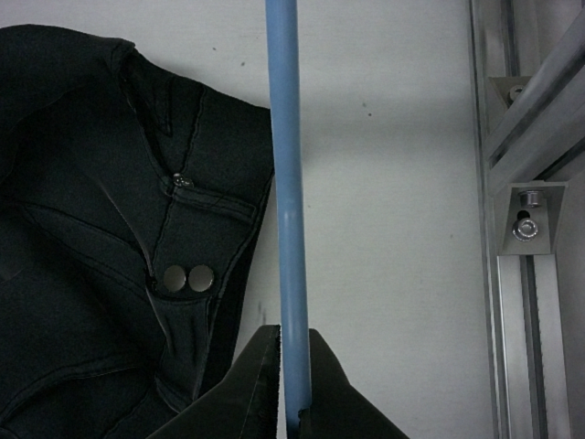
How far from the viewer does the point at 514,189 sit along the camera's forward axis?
0.394 meters

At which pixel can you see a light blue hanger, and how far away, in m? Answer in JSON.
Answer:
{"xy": [284, 62], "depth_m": 0.081}

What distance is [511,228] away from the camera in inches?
16.48

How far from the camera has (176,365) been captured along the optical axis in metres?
0.438

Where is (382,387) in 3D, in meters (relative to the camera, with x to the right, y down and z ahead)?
(0.062, 0.116, 0.447)

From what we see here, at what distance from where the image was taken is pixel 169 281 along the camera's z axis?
1.383 ft

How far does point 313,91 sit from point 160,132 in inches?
4.95

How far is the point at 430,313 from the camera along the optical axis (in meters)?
0.454

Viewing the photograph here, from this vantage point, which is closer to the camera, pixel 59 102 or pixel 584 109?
pixel 584 109

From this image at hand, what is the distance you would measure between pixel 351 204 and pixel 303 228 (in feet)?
1.238

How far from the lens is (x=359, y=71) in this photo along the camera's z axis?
491 millimetres

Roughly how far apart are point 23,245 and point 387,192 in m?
0.259

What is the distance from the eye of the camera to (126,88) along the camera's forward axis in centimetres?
42.3

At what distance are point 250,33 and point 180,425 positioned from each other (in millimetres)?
450

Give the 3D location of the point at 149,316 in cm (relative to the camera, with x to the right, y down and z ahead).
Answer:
(-10.2, 6.9, 46.1)

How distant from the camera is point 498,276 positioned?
416 millimetres

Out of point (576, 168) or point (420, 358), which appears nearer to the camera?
point (576, 168)

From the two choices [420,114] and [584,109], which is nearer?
[584,109]
